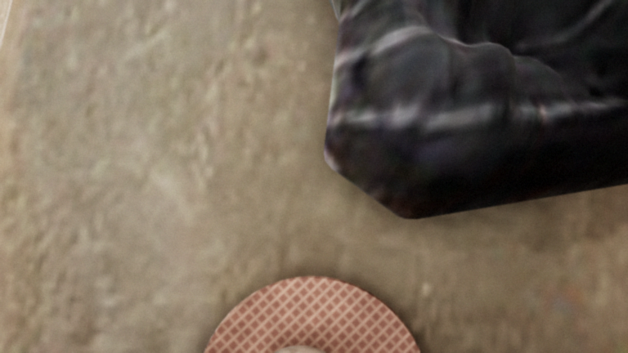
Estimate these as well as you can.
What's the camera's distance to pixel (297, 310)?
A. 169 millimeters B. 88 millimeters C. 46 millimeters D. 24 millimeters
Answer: B
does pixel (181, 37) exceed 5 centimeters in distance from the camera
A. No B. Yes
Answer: B
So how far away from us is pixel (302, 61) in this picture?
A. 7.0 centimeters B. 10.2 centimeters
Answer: B
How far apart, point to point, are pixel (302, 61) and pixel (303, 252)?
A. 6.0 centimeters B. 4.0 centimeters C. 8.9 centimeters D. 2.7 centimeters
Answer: A
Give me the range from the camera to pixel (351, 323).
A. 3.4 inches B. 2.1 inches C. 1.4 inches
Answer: A
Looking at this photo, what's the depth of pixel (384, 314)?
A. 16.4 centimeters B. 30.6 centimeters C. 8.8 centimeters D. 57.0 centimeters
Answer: C
